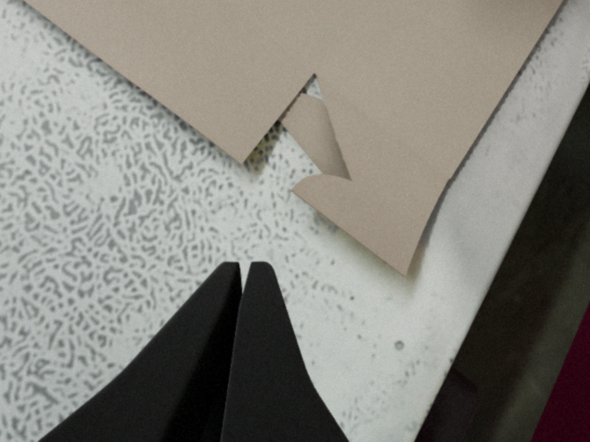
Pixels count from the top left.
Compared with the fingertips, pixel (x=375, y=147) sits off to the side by 44 mm right.
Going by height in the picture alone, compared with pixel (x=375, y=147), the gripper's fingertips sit lower.
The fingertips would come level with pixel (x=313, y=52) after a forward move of 154 mm.
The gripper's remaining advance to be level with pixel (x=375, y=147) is 127 mm.
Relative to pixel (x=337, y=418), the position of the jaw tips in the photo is higher.
